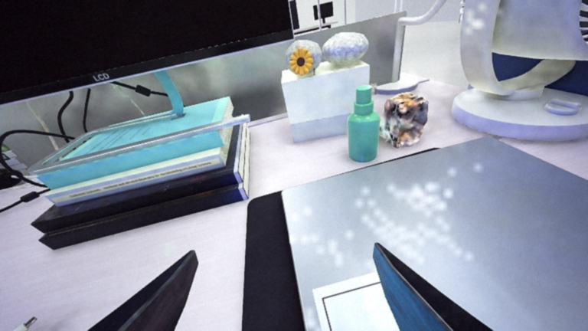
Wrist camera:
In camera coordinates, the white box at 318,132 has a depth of 16 inches.
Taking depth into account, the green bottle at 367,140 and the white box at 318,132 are 5 inches apart.
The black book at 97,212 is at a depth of 11 inches.
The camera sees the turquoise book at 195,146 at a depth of 12 inches.
